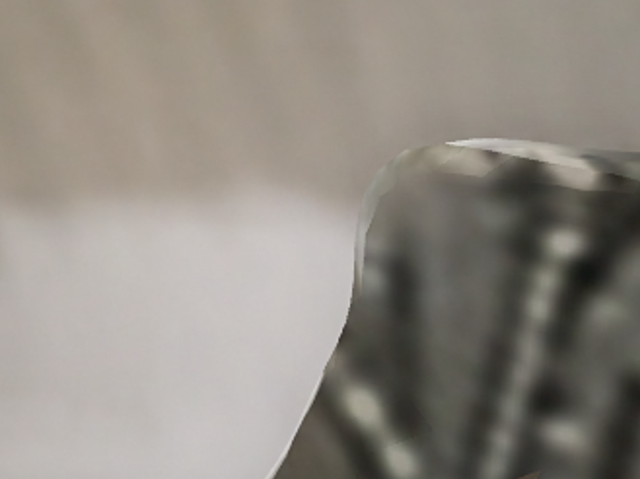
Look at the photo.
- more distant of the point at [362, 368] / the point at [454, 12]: point at [454, 12]
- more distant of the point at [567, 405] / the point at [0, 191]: point at [0, 191]
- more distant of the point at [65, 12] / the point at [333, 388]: point at [65, 12]
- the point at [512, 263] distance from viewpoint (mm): 70
